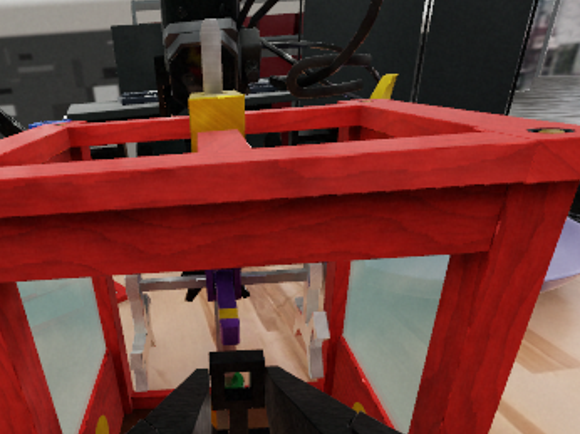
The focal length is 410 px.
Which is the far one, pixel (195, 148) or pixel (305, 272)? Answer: Pixel (305, 272)
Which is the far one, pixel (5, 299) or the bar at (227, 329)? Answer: The bar at (227, 329)
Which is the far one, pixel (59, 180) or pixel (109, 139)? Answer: Pixel (109, 139)
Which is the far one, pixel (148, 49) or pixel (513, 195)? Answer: Pixel (148, 49)
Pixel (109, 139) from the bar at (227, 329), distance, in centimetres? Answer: About 9.5 cm
